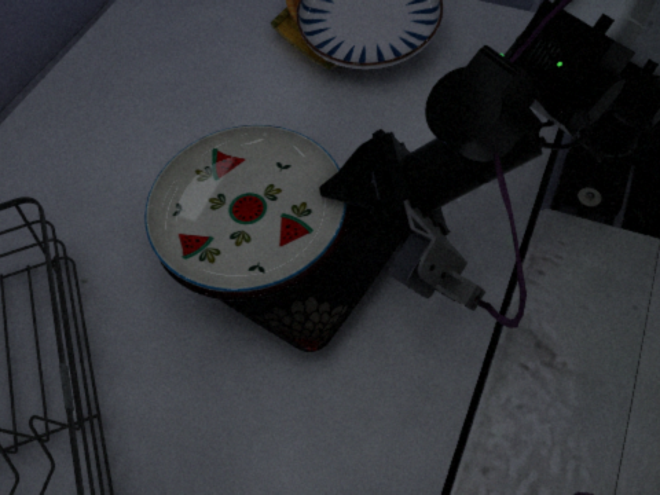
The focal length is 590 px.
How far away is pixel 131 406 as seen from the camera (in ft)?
1.951

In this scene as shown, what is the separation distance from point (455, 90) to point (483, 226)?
284 mm

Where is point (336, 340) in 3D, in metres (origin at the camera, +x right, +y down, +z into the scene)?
(0.006, 0.098, 0.618)

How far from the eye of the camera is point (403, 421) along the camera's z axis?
571 millimetres

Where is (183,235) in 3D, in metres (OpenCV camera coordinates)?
(-0.146, -0.012, 0.586)

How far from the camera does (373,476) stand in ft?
1.795

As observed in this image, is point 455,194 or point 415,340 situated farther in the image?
point 415,340

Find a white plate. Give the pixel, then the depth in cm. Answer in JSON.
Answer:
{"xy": [206, 228], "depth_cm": 58.9}

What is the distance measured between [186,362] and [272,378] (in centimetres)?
9.4

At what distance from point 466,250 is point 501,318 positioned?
8.17 inches

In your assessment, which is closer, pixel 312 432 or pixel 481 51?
pixel 481 51

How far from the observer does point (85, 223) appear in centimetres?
71.5

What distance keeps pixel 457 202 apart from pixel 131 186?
40.5 cm

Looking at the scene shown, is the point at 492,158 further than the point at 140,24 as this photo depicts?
No

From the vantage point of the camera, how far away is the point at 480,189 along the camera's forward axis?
70.7 cm

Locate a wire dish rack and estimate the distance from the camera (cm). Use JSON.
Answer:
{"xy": [79, 483], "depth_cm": 44.9}

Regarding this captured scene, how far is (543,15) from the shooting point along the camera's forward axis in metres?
0.460

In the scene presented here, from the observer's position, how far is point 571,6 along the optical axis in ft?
1.466

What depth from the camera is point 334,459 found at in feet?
1.826
